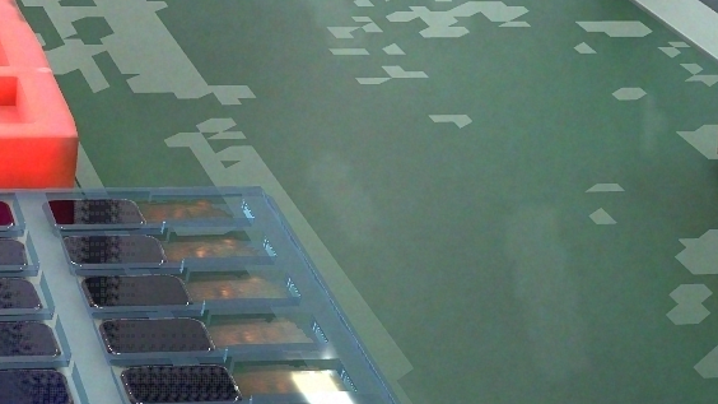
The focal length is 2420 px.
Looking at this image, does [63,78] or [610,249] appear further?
[63,78]

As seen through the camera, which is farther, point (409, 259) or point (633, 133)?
point (633, 133)

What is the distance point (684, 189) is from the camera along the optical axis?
3.702 ft

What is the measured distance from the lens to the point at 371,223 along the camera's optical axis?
1.051 m

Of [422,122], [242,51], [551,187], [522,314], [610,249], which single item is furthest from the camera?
[242,51]

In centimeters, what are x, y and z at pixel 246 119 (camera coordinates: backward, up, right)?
(-117.0, 4.0, -5.4)

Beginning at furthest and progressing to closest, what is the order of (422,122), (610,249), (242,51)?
(242,51), (422,122), (610,249)

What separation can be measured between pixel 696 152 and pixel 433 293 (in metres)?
0.247

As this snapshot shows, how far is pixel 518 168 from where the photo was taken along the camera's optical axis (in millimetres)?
1136

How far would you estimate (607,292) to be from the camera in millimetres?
1000

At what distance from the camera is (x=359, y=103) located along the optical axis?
1.208 meters

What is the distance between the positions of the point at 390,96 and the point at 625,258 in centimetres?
22.3

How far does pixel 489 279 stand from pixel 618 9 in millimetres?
448

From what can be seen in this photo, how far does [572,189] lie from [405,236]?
4.33 inches

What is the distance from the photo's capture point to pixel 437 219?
106.3 centimetres

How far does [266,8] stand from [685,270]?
40.1 centimetres

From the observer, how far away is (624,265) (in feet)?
3.379

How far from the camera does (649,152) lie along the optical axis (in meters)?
1.175

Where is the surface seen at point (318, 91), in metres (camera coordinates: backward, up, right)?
(-1.222, 0.056, -0.020)

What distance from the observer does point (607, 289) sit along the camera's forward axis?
39.47 inches

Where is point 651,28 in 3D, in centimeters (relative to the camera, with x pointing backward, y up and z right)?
(-138.2, 9.8, 16.6)

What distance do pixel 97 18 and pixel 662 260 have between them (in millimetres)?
402

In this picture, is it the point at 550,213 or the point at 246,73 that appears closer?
the point at 550,213
